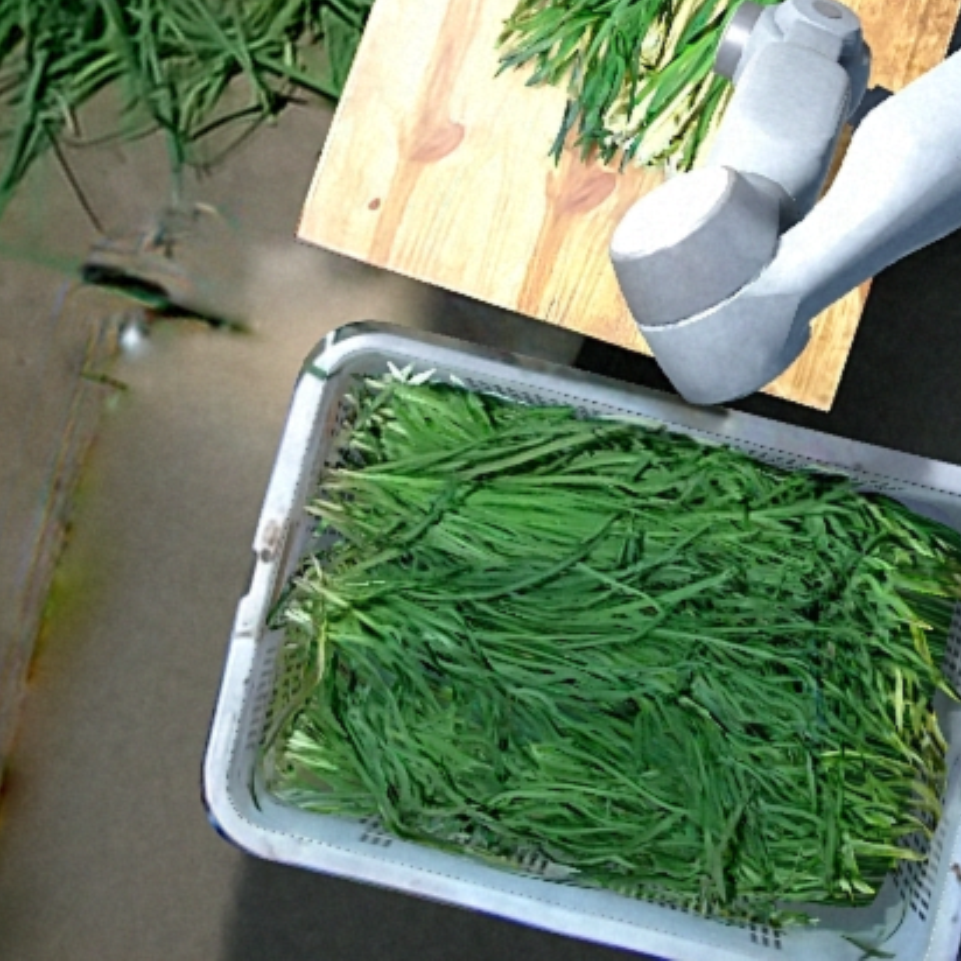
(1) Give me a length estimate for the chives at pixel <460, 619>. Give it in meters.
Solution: roughly 0.61 meters
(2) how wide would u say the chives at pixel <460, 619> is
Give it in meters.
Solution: roughly 0.43 meters
